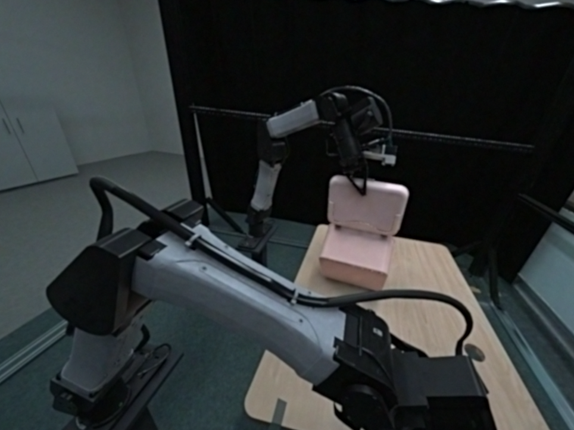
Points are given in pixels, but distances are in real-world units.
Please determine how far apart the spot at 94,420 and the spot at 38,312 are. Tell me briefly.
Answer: Just about 1.44 metres.
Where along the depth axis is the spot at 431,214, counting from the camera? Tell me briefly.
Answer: Roughly 1.86 metres from the viewpoint.
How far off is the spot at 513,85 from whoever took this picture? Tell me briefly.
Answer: About 1.24 metres.
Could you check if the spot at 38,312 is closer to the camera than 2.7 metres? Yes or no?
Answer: Yes
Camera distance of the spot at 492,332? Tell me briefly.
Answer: 0.55 metres.
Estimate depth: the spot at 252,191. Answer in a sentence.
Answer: It's roughly 2.36 metres from the lens.
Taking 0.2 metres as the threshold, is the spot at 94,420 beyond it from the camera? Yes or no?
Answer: Yes
